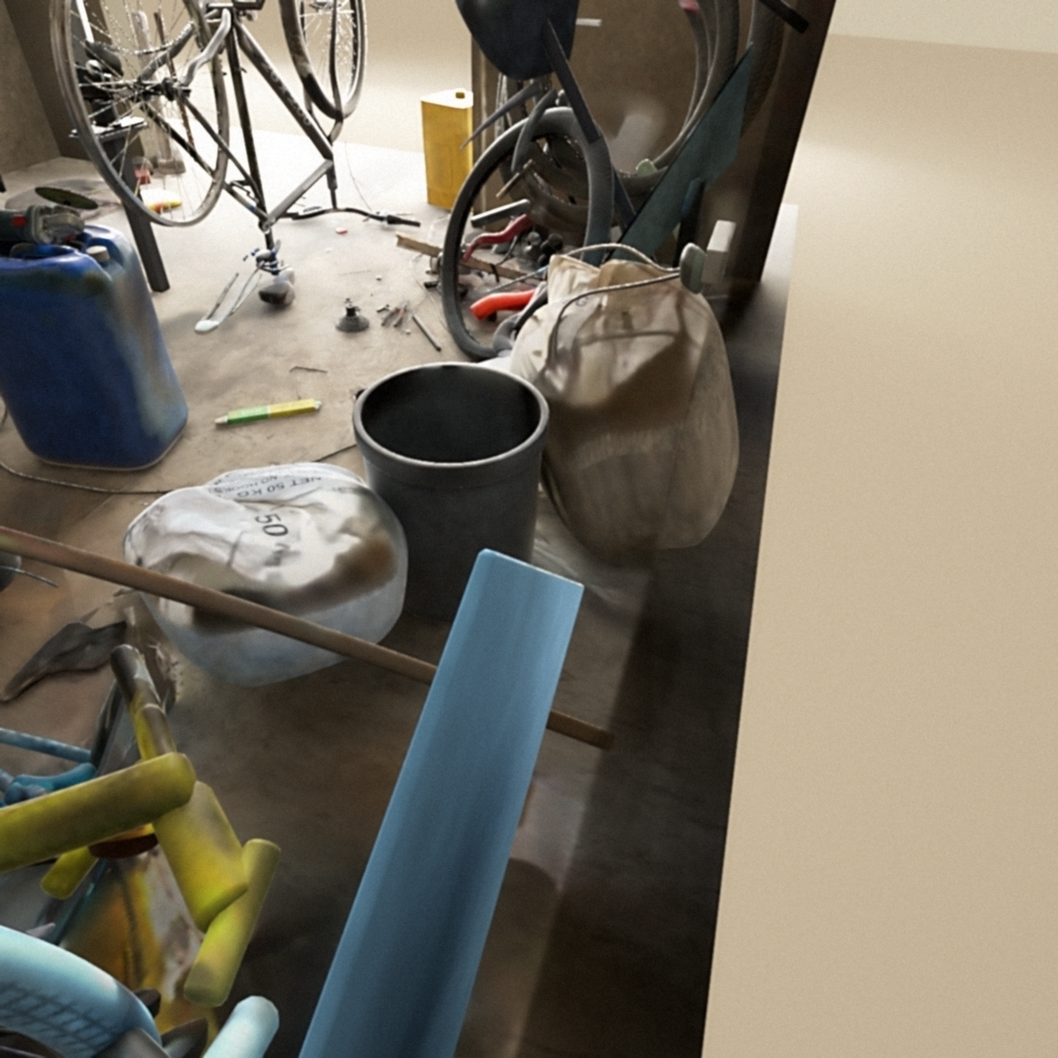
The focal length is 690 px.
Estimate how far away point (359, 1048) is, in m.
0.305
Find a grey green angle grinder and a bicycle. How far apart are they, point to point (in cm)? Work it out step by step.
Grey green angle grinder: pixel (48, 221), depth: about 129.2 cm
Bicycle: pixel (210, 21), depth: about 178.6 cm
Offset in the image plane: about 73.8 cm
Depth offset = 178.6 - 129.2 = 49.4 cm
Total distance = sqrt(offset in the image plane^2 + depth offset^2) = sqrt(73.8^2 + 49.4^2) = 88.8 cm
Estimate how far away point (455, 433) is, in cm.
131.3
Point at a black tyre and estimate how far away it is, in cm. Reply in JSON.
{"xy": [470, 188], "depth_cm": 199.7}
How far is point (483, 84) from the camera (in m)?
2.427
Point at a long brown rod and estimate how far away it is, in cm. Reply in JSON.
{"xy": [143, 583], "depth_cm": 77.7}
